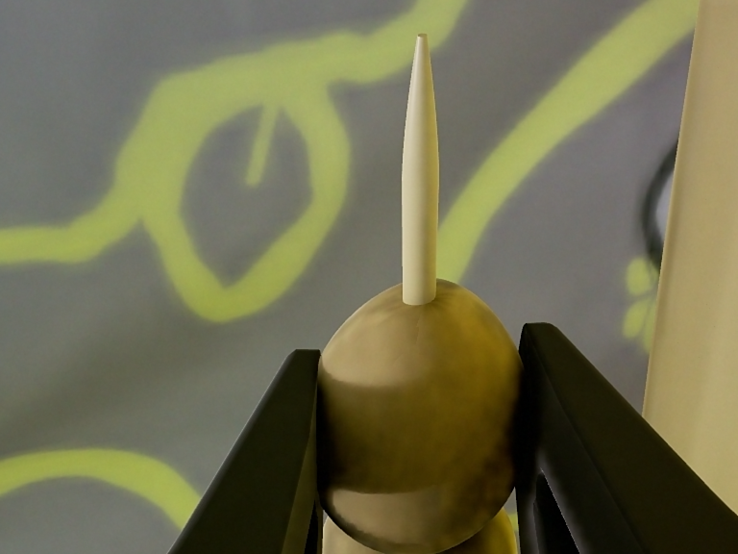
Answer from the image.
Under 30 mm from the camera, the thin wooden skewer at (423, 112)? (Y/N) N
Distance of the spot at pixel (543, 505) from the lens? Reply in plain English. Close to 79 mm.
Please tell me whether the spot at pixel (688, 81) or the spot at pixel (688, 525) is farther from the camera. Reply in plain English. I'd go with the spot at pixel (688, 81).
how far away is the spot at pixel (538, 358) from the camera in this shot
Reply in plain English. I'd estimate 77 mm.
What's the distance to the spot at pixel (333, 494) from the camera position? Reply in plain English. Around 79 mm.
